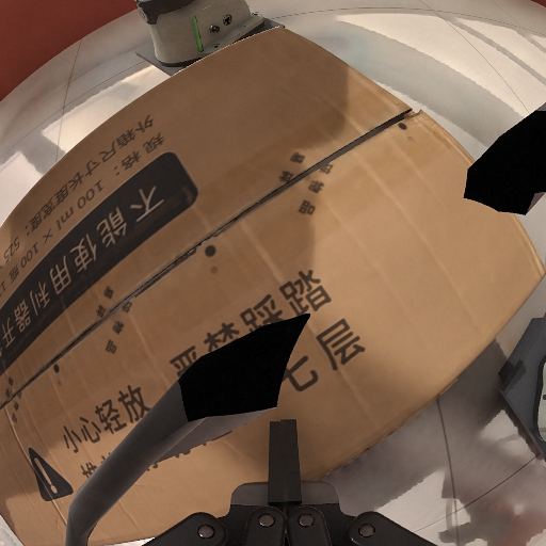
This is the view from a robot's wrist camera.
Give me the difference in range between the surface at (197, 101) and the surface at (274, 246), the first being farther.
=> About 2.4 centimetres.
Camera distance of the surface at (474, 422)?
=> About 34.5 centimetres.
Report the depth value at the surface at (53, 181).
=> About 16.6 centimetres.
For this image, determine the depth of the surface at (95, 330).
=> About 14.6 centimetres.
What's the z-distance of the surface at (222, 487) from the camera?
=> About 12.1 centimetres.
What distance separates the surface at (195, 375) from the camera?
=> About 2.0 centimetres.
